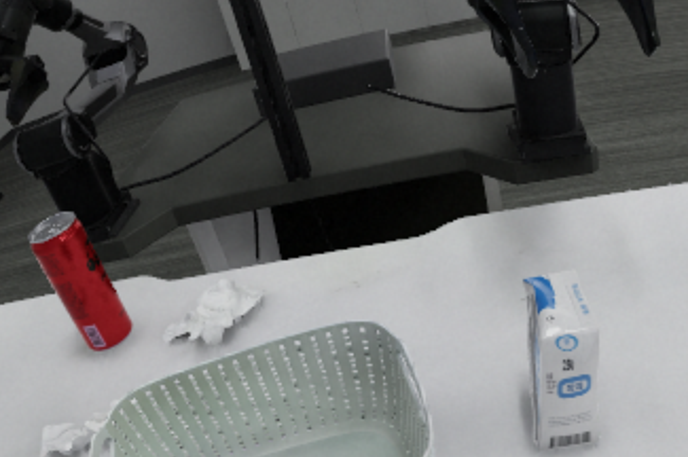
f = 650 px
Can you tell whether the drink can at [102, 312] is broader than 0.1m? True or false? False.
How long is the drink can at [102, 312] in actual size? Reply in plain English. The length of the drink can at [102, 312] is about 0.155m.
